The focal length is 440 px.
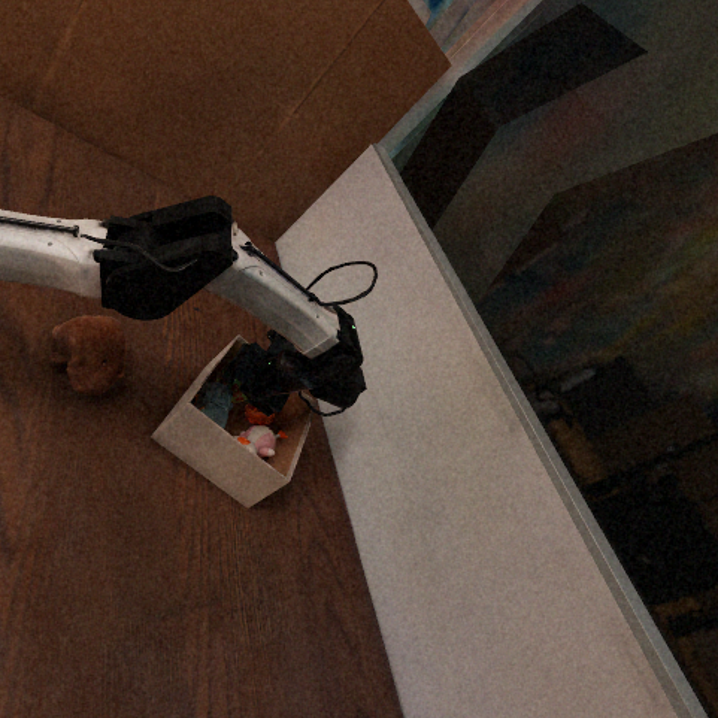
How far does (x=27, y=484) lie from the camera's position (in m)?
0.48

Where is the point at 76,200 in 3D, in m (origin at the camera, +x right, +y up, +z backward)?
(-0.495, 0.277, -0.759)

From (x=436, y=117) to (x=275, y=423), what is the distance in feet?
2.51

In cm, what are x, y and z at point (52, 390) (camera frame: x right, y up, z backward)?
(-39.1, -4.0, -55.5)

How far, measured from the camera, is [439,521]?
717 millimetres

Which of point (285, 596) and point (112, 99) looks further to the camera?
point (112, 99)

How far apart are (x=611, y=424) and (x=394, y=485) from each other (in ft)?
1.18

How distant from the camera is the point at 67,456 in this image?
52.7cm

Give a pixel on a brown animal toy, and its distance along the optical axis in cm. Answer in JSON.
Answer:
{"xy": [103, 359], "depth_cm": 54.7}

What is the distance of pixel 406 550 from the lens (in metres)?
0.74

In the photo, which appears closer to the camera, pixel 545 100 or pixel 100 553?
pixel 100 553

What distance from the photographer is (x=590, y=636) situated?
554 millimetres

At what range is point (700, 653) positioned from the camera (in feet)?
1.72

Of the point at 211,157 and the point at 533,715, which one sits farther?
the point at 211,157

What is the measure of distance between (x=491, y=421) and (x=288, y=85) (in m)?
0.77

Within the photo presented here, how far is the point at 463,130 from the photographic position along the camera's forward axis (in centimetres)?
92.9

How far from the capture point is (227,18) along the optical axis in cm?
76.4

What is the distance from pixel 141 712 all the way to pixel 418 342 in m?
0.64
